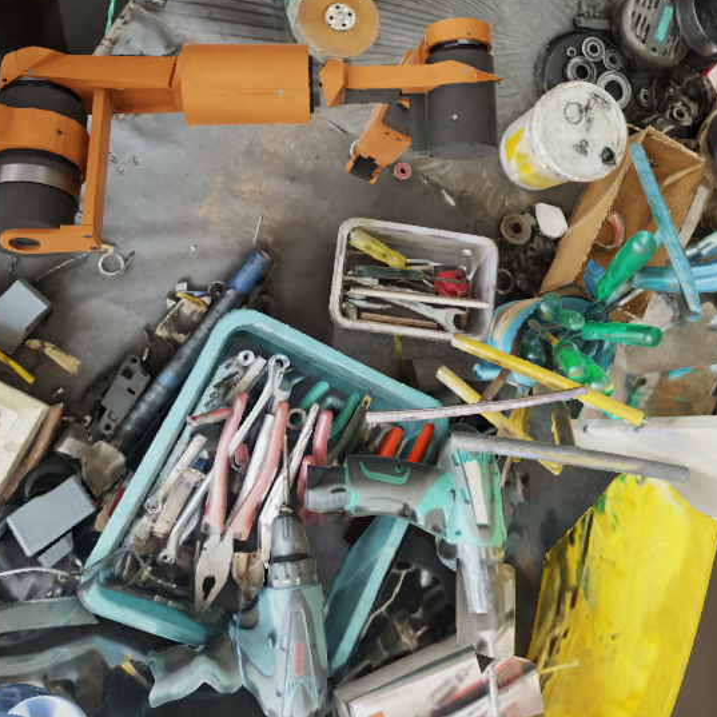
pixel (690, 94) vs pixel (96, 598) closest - Pixel (96, 598).
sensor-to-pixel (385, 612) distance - 40.1 inches.
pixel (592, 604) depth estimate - 39.7 inches.
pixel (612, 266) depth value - 36.0 inches.
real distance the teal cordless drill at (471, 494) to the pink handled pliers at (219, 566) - 9.7 inches.
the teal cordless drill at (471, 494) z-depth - 38.5 inches.
